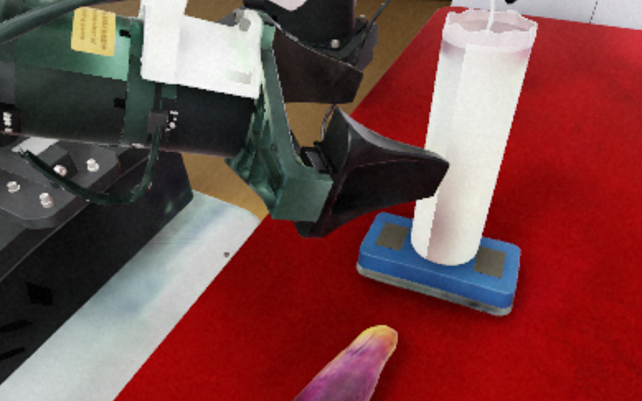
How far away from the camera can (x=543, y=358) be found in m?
0.325

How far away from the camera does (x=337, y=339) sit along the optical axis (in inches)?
13.39

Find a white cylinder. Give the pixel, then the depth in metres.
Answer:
(477,109), 0.278 metres

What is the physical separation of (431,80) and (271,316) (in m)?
0.373

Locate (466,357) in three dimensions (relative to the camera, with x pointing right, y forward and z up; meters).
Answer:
(0.096, 0.327, -0.104)

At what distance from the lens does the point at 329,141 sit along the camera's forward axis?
19.8 cm

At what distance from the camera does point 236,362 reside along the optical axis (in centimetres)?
32.9

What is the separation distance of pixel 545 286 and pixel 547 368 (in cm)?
6.9

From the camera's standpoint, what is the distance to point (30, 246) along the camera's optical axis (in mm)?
377

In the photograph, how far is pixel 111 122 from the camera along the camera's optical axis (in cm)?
19.6

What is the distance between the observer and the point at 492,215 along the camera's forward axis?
42.3 cm

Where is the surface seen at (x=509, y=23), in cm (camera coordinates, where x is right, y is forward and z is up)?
(10.9, 28.8, 10.3)

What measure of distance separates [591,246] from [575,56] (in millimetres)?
329

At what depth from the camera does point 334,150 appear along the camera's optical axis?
0.194 metres
